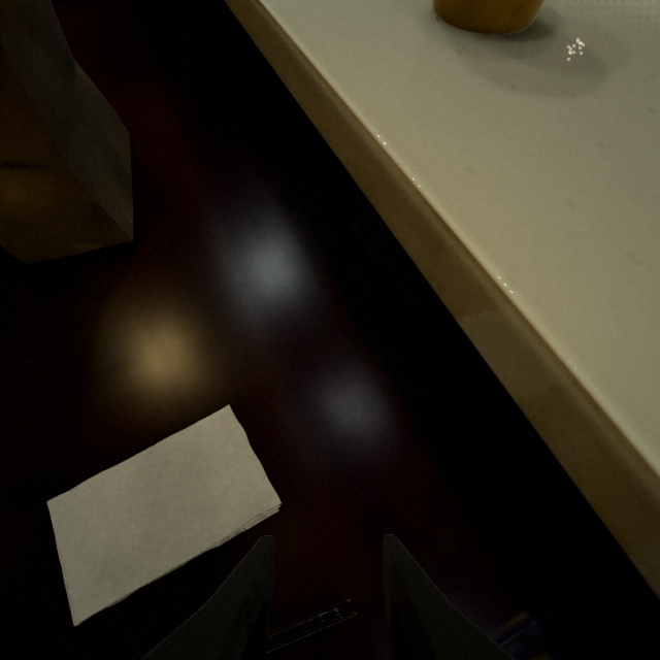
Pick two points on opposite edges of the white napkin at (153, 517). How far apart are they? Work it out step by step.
True span: about 9.0 cm
Endpoints: (123, 462), (180, 566)
Span in the image = sqrt((180 - 123)^2 + (566 - 462)^2) = 119 px
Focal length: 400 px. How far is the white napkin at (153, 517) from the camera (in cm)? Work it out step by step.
Depth = focal length * true span / span in the image = 400 * 9.0 / 119 = 30.3 cm
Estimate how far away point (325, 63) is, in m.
0.191
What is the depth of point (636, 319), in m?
0.116
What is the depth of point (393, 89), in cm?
18.0
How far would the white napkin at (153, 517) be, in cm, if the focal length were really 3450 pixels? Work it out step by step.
Depth = focal length * true span / span in the image = 3450 * 9.0 / 119 = 260.9 cm
